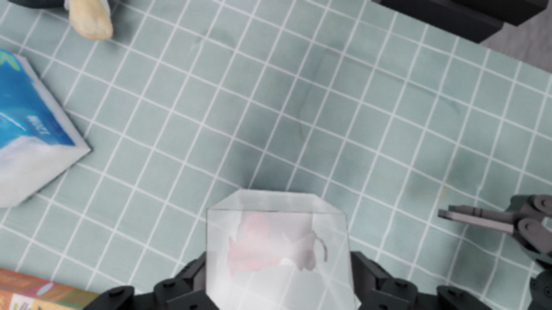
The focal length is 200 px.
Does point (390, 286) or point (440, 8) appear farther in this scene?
point (440, 8)

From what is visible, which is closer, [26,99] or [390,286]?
[390,286]

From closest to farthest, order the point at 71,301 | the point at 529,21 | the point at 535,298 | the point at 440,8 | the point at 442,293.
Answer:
the point at 442,293, the point at 535,298, the point at 71,301, the point at 440,8, the point at 529,21

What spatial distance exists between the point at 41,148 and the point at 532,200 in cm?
39.0

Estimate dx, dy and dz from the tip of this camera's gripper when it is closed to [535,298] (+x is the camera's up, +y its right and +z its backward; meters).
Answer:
(-0.028, 0.178, -0.005)

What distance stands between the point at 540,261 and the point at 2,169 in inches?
17.06

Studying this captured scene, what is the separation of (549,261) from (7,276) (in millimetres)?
459

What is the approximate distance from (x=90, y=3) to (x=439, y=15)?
15.13 inches

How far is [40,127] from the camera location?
19.4 cm

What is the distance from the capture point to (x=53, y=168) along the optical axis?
20.7cm

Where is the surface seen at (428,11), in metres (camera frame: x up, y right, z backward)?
(0.180, 0.191, -0.255)

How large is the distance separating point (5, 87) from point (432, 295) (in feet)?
1.193

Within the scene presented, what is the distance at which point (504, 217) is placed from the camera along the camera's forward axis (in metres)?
0.146

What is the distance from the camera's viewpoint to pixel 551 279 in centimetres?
13.4

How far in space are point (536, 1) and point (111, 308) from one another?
423 mm

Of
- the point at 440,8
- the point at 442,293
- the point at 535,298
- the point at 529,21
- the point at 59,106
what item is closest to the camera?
the point at 442,293

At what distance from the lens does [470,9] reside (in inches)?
9.52

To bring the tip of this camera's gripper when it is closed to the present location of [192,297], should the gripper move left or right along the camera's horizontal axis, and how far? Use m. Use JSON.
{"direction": "left", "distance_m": 0.033}

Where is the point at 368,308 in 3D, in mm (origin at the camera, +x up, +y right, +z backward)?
(-49, 30, -65)

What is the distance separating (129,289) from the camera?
0.084 metres

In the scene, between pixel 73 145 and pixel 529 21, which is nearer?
pixel 73 145

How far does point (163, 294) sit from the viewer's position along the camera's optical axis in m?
0.081

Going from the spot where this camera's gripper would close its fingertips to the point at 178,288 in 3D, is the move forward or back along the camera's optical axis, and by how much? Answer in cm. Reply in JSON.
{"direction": "back", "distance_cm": 5.2}

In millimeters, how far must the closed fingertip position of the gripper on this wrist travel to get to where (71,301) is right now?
219

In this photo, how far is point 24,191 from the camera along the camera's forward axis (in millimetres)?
206

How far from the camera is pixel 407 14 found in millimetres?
269

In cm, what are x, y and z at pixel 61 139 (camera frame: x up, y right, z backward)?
(1.6, -21.4, -20.3)
